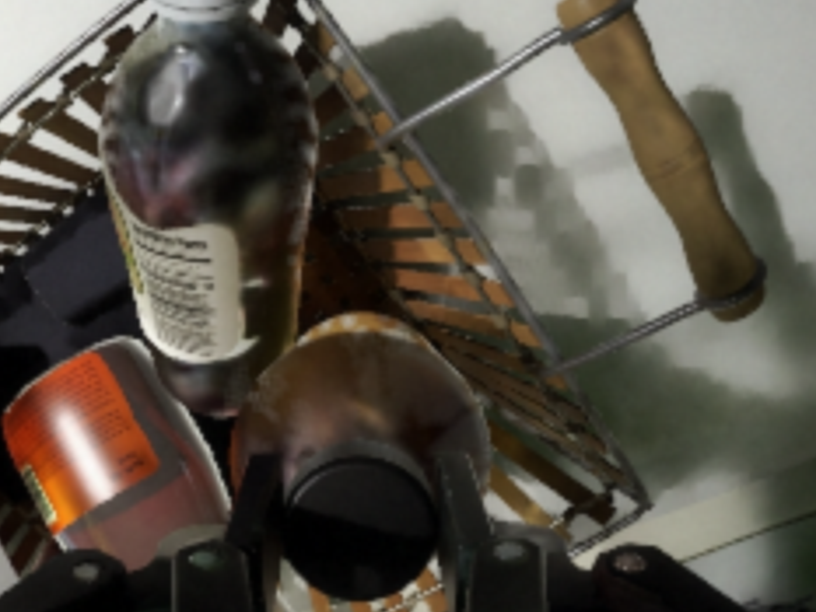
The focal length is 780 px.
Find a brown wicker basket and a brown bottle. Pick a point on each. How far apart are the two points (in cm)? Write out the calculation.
Brown wicker basket: at (653, 141), depth: about 19.4 cm
Brown bottle: at (204, 183), depth: about 20.9 cm
Offset in the image plane: about 12.0 cm
Depth offset = 20.9 - 19.4 = 1.5 cm
Total distance = sqrt(offset in the image plane^2 + depth offset^2) = sqrt(12.0^2 + 1.5^2) = 12.1 cm
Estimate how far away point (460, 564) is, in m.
0.123
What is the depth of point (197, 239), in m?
0.222
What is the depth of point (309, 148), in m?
0.231
